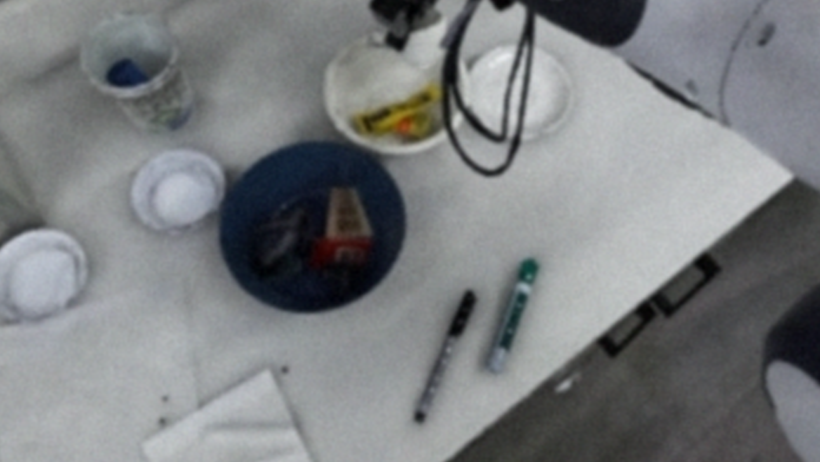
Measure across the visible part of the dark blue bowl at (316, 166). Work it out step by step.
Actual size ≈ 17.6 cm
Opposite edges: (219, 227), (404, 227)
Size in pixels = 404 - 219 = 185 px
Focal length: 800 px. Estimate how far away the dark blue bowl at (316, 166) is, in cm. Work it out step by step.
Depth = focal length · actual size / size in pixels = 800 · 17.6 / 185 = 76.1 cm
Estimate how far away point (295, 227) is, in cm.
75.8
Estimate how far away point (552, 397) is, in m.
1.61
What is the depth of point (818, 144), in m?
0.34
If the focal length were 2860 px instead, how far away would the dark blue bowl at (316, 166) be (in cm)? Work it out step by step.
Depth = focal length · actual size / size in pixels = 2860 · 17.6 / 185 = 272.1 cm
